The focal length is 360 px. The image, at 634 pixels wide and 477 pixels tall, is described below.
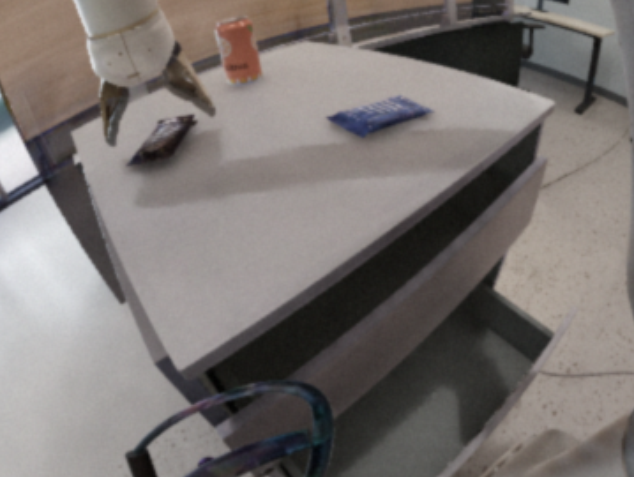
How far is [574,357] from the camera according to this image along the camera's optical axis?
38.63 inches

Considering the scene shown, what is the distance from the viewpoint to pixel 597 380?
89.9 centimetres

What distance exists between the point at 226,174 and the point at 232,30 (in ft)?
1.052

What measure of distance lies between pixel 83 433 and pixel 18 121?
1.048 metres

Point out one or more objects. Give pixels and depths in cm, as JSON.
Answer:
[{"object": "snack bar", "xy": [373, 112], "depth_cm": 40.9}, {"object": "orange red soda can", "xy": [232, 46], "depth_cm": 53.8}]

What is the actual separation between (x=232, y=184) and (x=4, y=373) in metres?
1.616

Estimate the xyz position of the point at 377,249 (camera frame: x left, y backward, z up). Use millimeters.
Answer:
(-46, -276, -9)

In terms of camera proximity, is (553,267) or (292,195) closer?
(292,195)

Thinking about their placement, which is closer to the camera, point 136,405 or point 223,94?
point 223,94

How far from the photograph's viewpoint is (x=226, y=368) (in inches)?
14.32

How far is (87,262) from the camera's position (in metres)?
1.583

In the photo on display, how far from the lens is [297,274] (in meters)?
0.250

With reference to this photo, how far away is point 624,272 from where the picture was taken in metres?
1.195

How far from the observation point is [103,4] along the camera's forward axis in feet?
0.766

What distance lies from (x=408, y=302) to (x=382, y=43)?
981 millimetres

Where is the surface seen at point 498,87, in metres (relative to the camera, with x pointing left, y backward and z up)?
(-0.296, -0.498, 0.241)

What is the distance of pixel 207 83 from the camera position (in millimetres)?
636

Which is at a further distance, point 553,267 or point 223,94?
point 553,267
